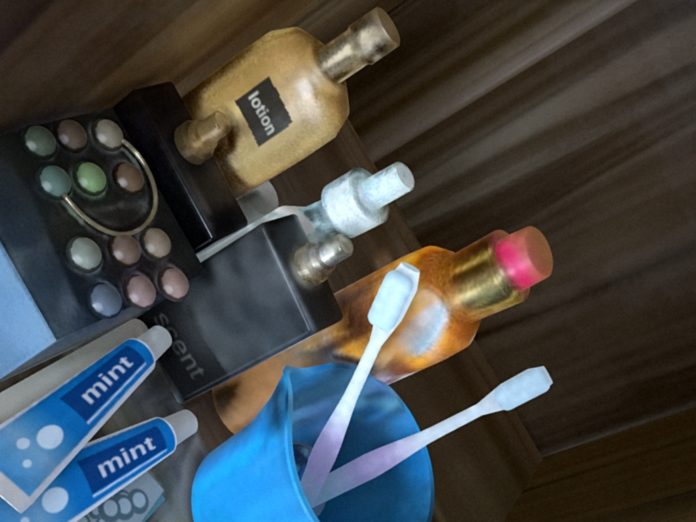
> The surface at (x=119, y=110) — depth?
490mm
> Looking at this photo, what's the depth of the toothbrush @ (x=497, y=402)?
497mm
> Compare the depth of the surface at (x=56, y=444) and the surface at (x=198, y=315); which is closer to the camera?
the surface at (x=56, y=444)
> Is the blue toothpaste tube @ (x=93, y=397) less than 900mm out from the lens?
yes
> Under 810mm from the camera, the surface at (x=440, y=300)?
yes
